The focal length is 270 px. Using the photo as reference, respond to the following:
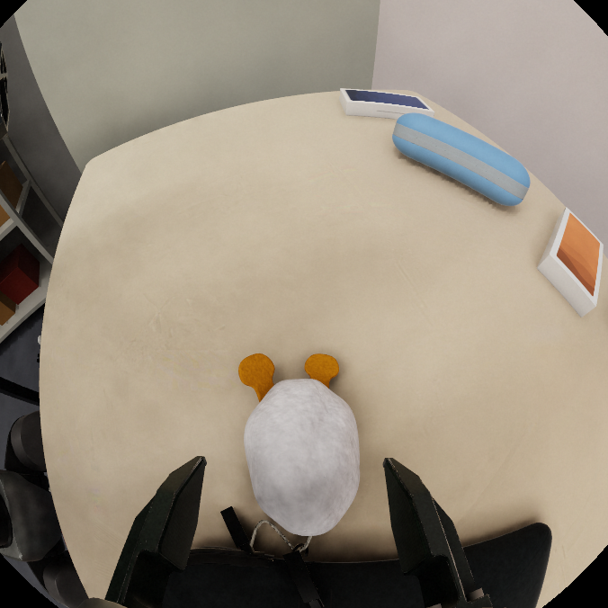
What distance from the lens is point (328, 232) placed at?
0.26 meters

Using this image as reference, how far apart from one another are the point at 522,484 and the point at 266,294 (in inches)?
10.85

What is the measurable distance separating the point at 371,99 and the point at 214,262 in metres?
0.42

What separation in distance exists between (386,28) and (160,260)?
38.15 inches

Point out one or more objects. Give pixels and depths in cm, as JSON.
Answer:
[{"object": "blue zipped case", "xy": [467, 157], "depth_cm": 25.9}]

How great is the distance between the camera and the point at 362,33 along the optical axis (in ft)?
1.79

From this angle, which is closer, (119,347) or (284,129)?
(119,347)

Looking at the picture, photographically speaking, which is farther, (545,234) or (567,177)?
(567,177)

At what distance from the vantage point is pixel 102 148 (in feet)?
1.35

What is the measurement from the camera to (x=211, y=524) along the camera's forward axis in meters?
0.14

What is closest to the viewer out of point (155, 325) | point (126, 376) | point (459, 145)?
point (126, 376)

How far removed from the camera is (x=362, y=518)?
0.14m

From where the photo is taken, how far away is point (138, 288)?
23.2 centimetres

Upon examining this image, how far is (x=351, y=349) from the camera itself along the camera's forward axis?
8.03 inches

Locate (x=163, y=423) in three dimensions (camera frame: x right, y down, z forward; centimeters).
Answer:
(-10.4, 9.0, 17.4)

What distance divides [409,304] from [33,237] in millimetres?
1391

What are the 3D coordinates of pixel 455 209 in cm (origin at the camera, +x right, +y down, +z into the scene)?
(18.4, -11.3, 28.4)

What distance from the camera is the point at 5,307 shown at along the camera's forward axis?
0.86 m
